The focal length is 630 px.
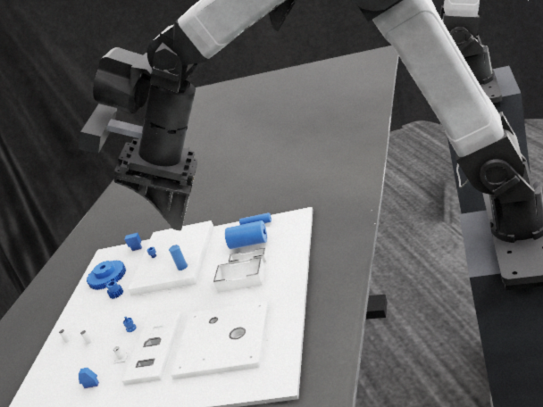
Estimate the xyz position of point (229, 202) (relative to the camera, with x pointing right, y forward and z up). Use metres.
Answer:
(-0.075, 1.120, 0.002)

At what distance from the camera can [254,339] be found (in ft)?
2.51

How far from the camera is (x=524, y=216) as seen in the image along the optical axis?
76.2 centimetres

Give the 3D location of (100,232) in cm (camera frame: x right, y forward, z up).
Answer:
(-31.6, 116.9, -5.4)

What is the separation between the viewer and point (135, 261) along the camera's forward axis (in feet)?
3.37

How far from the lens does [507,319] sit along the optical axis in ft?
2.62

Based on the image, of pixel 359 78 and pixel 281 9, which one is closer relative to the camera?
pixel 281 9

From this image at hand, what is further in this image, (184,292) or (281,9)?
(281,9)

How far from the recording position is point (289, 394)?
687 millimetres

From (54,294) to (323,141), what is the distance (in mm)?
560

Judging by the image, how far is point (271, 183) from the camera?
3.716 ft

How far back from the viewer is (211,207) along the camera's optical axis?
3.685 ft

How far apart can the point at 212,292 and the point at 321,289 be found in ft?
0.53

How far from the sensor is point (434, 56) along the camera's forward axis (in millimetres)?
684

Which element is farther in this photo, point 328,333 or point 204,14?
point 328,333

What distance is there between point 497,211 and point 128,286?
545mm

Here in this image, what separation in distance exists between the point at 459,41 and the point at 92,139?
2.303ft
